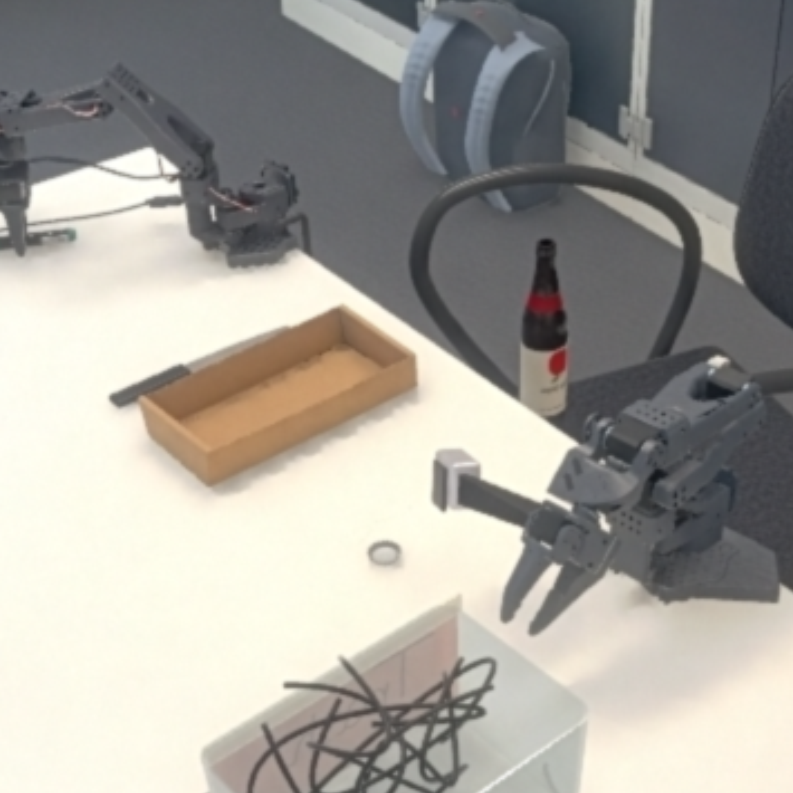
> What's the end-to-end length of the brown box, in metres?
0.26 m
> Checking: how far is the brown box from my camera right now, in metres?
1.58 m
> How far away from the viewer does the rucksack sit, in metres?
3.20 m
